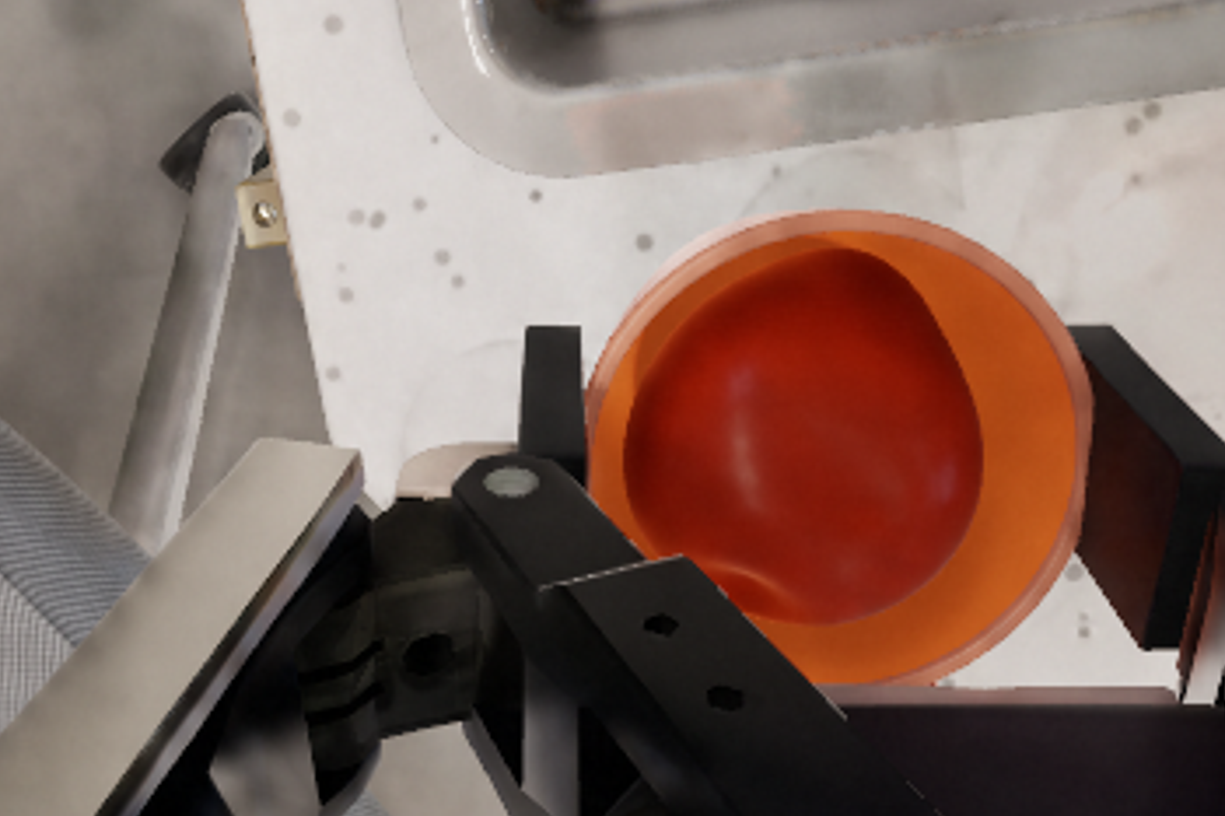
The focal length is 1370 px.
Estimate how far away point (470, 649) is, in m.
0.124
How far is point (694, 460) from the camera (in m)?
0.151
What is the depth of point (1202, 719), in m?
0.094
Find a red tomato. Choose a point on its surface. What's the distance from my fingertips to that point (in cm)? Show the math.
Where the fingertips would meet: pixel (803, 371), depth: about 17.0 cm
Red tomato: pixel (873, 457), depth: about 14.9 cm
Ahead = object depth - fingertip depth = 14.9 - 17.0 = -2.1 cm
Right of the fingertips: about 0.4 cm
Down from the fingertips: about 0.9 cm
Straight-line distance = sqrt(ahead^2 + right^2 + down^2) = sqrt((-2.1)^2 + 0.4^2 + 0.9^2) = 2.3 cm
